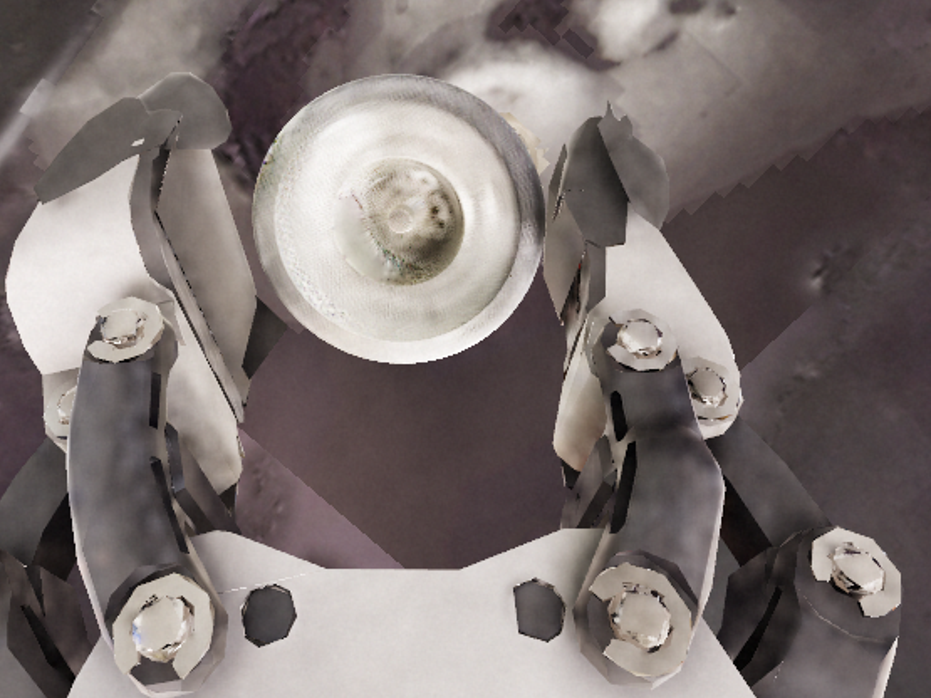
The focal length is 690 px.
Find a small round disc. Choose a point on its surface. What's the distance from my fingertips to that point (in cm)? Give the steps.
Where the fingertips would meet: pixel (394, 151), depth: about 13.1 cm
Small round disc: pixel (366, 257), depth: about 14.4 cm
Forward = object depth - fingertip depth = 14.4 - 13.1 = 1.3 cm
Right of the fingertips: about -0.6 cm
Down from the fingertips: about 2.0 cm
Straight-line distance = sqrt(forward^2 + right^2 + down^2) = sqrt(1.3^2 + (-0.6)^2 + 2.0^2) = 2.5 cm
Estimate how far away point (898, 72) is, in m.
0.193
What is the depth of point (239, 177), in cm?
21.8
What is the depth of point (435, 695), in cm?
6.2
